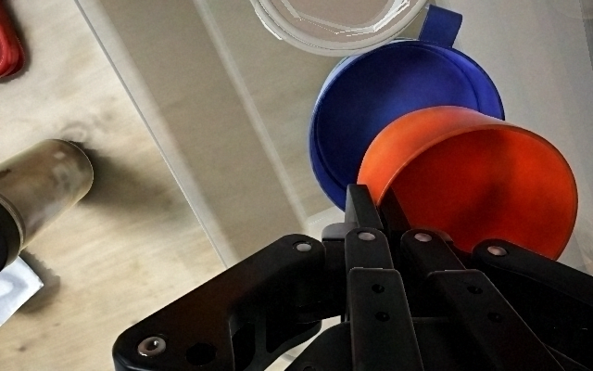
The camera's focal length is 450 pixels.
the spice bottle at (24, 183) L/R of the fingertips: Left.
TCP to the spice bottle at (24, 183) along tool axis: 0.078 m.
